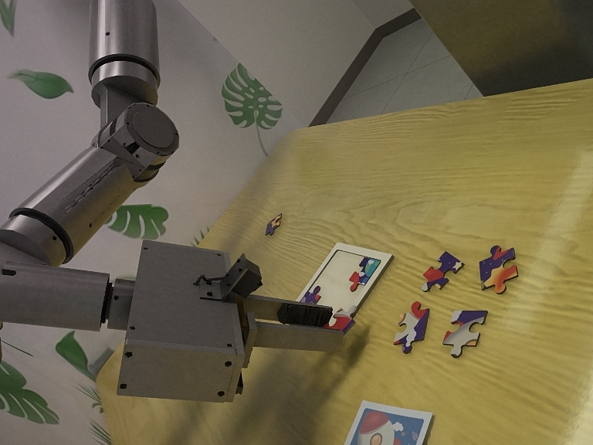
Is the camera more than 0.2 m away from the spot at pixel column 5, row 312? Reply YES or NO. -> YES
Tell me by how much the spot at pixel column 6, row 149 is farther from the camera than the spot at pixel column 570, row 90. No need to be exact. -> The spot at pixel column 6, row 149 sits 0.37 m further back.
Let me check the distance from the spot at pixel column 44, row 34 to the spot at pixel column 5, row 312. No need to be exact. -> approx 0.66 m
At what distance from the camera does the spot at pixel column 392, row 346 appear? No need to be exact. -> Around 0.46 m.
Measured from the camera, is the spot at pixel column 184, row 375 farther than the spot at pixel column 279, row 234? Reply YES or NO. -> NO
